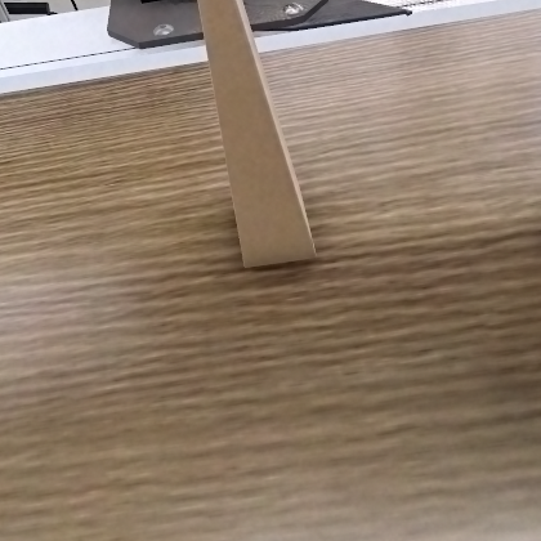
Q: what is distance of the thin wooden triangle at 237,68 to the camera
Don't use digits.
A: nine centimetres
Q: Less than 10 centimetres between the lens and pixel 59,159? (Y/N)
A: N
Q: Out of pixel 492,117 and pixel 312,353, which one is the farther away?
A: pixel 492,117
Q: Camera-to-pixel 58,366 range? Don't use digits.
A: twelve centimetres
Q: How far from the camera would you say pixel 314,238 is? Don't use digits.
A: fourteen centimetres
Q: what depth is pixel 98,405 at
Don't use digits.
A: twelve centimetres
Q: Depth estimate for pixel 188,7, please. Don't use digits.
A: twenty-four centimetres
